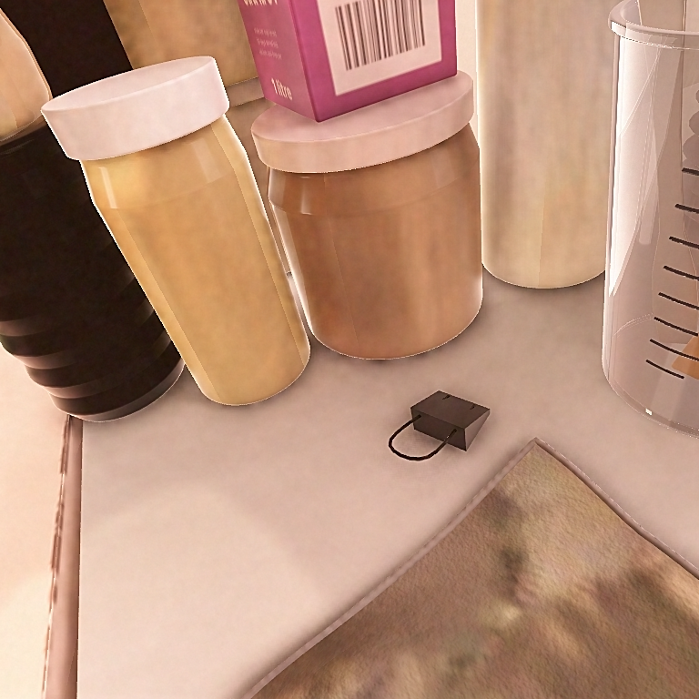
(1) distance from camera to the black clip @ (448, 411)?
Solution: 7.5 inches
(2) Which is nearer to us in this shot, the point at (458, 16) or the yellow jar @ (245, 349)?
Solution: the yellow jar @ (245, 349)
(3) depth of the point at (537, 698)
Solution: 4.8 inches
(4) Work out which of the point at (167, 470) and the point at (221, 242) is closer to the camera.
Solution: the point at (221, 242)
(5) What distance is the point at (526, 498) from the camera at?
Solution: 6.4 inches
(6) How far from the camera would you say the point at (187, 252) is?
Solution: 7.0 inches
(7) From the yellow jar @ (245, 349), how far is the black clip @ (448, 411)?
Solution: 3.6 inches
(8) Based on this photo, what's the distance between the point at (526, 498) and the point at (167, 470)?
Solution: 5.9 inches
